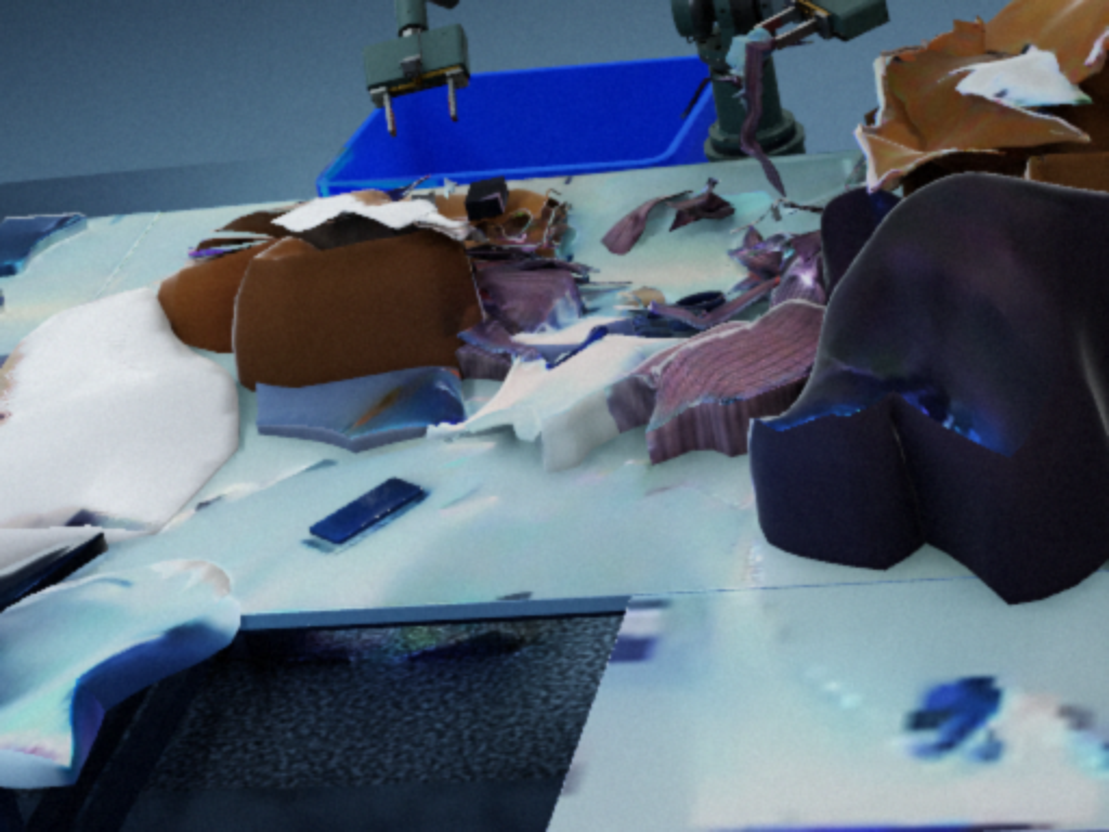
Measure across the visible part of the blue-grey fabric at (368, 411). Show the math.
Physical size ≈ 28.3 cm
Opposite edges: (255, 423), (463, 401)
Size in the image = √((463 - 255)² + (423 - 401)²) = 209 px
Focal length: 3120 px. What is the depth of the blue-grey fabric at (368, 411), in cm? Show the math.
Depth = focal length × physical size / size in the image = 3120 × 28.3 / 209 = 422.5 cm
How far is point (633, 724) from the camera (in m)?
3.344
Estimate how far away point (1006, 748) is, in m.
3.171
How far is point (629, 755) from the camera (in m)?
3.294
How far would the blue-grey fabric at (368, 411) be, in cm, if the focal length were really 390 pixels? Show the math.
Depth = focal length × physical size / size in the image = 390 × 28.3 / 209 = 52.8 cm
